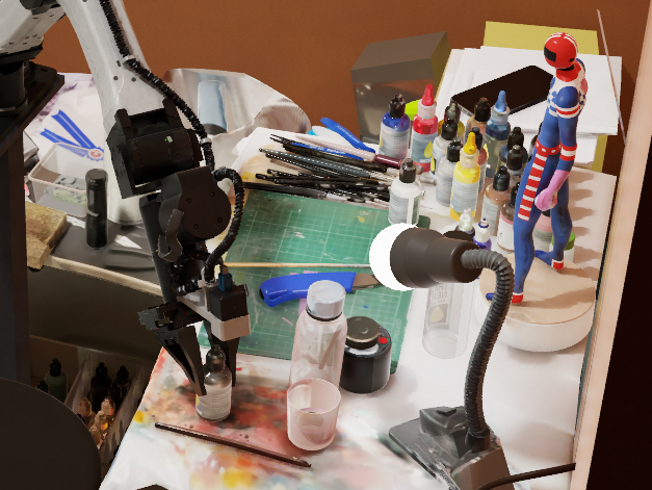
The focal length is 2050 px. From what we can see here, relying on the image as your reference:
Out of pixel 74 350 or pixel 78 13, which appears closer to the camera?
pixel 78 13

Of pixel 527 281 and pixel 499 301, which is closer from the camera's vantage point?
pixel 499 301

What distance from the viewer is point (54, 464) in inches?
99.02

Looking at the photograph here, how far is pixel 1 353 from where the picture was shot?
2.757 metres

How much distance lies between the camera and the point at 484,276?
7.520ft

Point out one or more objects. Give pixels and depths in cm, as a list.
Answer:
- grey paint bottle (218,388): 210.1 cm
- blue paint bottle (396,138): 251.1 cm
- frosted plastic cup (298,395): 212.0 cm
- clamp lamp (420,258): 197.9 cm

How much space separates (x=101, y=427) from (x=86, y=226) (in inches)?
11.95

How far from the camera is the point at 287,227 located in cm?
241.0

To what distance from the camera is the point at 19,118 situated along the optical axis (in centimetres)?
252.6

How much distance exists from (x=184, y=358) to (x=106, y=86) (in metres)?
0.290

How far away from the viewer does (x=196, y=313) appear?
6.827 ft

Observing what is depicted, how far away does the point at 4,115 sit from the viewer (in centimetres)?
251.6

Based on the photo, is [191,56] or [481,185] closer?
[481,185]

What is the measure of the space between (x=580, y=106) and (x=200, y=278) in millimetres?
435

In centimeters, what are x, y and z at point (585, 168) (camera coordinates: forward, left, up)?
(284.4, -36.0, 10.7)

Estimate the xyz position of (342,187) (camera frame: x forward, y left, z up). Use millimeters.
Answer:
(2467, -20, 69)

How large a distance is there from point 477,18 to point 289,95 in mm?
358

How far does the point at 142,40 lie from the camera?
134.31 inches
